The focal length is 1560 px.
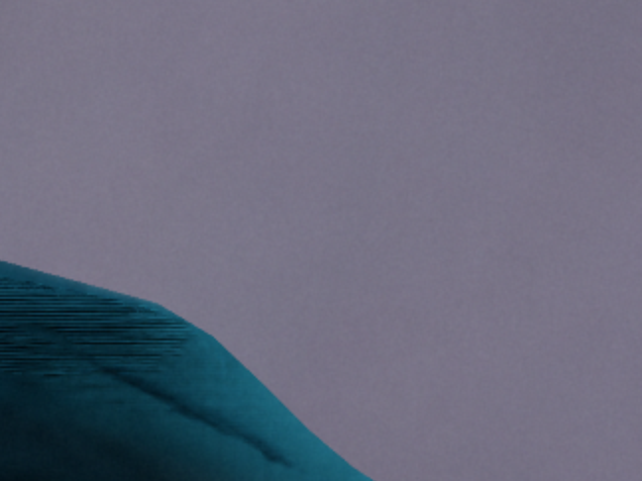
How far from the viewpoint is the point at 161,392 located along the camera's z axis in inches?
5.31

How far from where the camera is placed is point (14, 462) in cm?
16.5

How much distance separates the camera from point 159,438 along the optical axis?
14.6 centimetres

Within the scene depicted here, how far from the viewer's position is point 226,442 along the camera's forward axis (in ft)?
0.48

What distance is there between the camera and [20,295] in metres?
0.12

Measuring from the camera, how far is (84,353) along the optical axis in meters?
0.13

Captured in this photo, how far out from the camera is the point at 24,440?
0.507 feet
